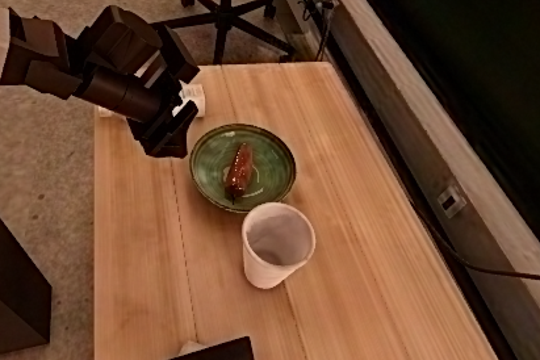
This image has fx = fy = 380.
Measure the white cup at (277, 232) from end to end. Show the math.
True size ≈ 11.3 cm
Edges: (275, 202), (281, 280)
Size in the image = √((281 − 275)² + (280 − 202)²) = 78 px
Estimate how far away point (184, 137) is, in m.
0.563
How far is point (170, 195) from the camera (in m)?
0.699
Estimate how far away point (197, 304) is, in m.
0.584
